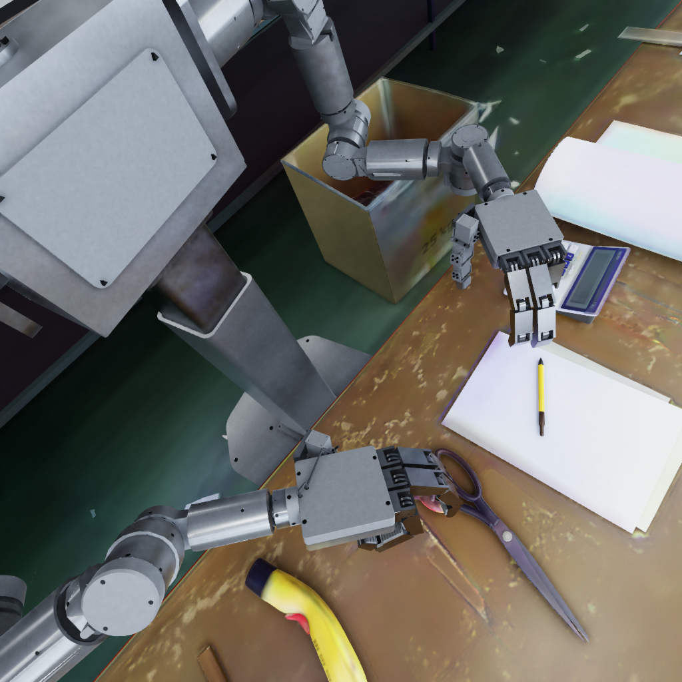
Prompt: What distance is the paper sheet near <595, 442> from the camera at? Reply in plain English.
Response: Looking through the camera, the paper sheet near <595, 442> is about 586 millimetres away.

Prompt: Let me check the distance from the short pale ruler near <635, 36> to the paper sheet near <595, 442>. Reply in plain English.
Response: As the crow flies, the short pale ruler near <635, 36> to the paper sheet near <595, 442> is 1139 millimetres.

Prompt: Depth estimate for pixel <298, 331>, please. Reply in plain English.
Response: From the lens, pixel <298, 331> is about 1921 millimetres away.

